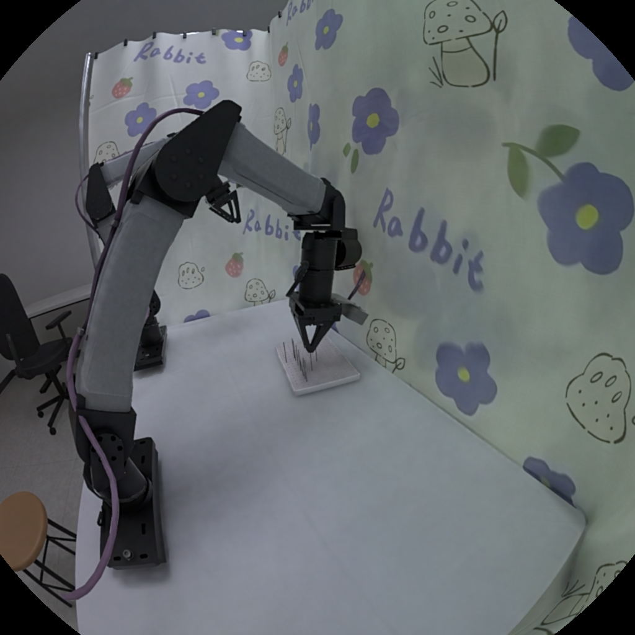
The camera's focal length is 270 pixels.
Answer this for the image: pixel (240, 374) closer to the camera than pixel (343, 543)? Reply YES or NO.
NO

What's the z-distance of pixel (170, 405) from the camera? Roughly is fine. Say it as you would aloud.
Forty-five centimetres

Depth-wise, pixel (353, 244) or pixel (297, 484): which comes first?
Pixel (297, 484)

Range to pixel (109, 209)? Roughly is fine. Say it as you would aloud.
Forty-three centimetres

Camera-to-pixel (357, 599) range? Roughly is fine. Say it as you would aloud.
Sixteen centimetres

Length of the straight line joining pixel (170, 405) and pixel (357, 599)? Roughly is fine. Say it as you would aloud.
Forty-four centimetres

